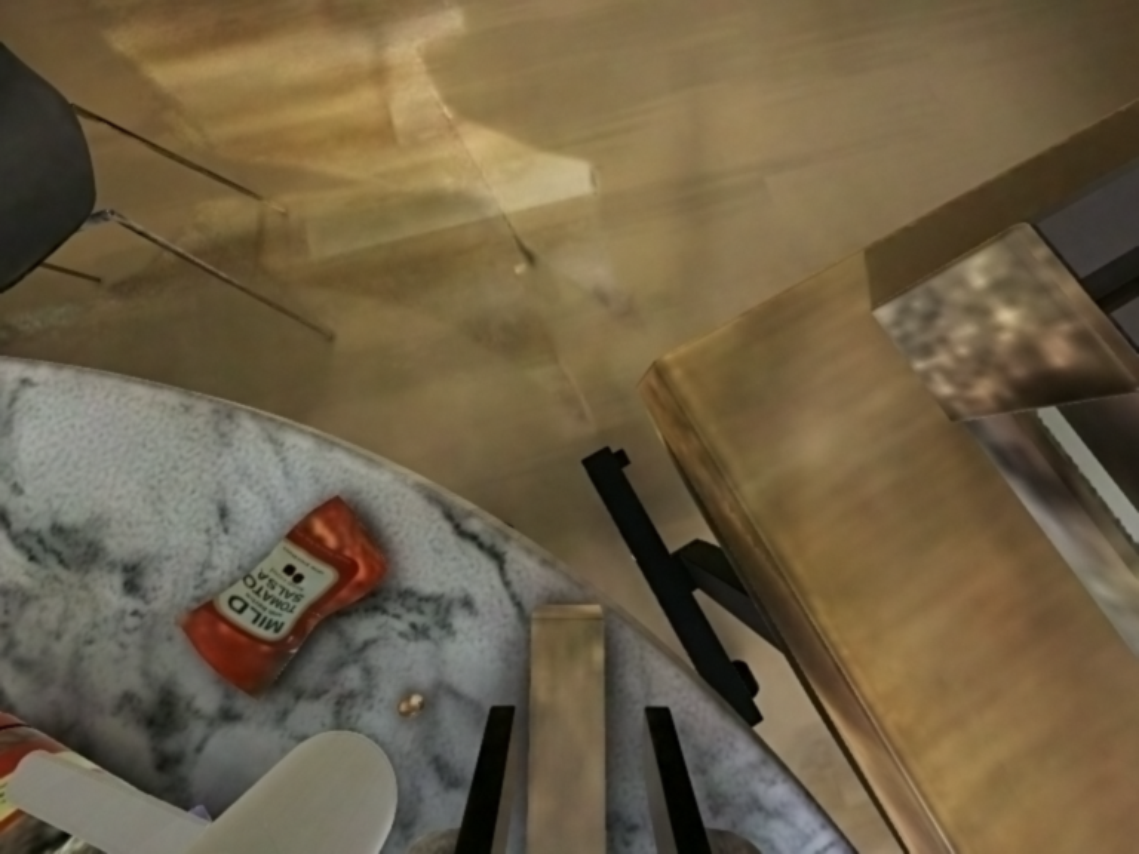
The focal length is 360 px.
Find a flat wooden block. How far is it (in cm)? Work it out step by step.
Position in the image: (568, 688)
Edges: (527, 729), (604, 729)
Size in pixels = 604 − 527 = 77 px
True size ≈ 2.5 cm
Distance from the camera = focal length × true size / size in pixels = 360 × 2.5 / 77 = 11.7 cm
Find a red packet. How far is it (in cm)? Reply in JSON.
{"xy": [269, 599], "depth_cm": 12.8}
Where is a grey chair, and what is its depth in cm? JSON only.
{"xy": [61, 193], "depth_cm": 49.1}
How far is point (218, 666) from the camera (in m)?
0.128
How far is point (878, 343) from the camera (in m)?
0.100
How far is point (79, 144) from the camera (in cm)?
50.4
